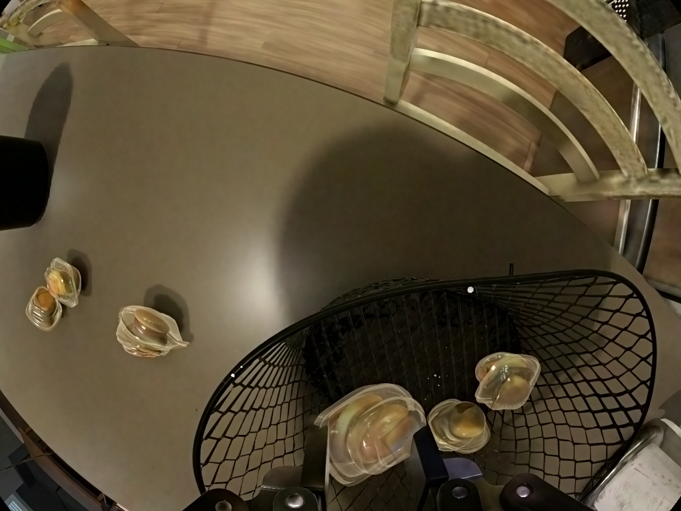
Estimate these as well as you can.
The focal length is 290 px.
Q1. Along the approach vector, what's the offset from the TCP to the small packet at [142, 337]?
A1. The small packet at [142, 337] lies ahead of the gripper tips, along the gripper axis, by 0.048 m.

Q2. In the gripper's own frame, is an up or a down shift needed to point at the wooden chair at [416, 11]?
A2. To aim directly at the wooden chair at [416, 11], the end effector must shift, in its own frame, up.

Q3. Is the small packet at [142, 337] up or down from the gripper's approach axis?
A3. For pointing at the small packet at [142, 337], the required vertical shift in the tool frame is up.

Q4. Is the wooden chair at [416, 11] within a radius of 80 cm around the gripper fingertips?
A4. yes

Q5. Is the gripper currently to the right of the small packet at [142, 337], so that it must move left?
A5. yes

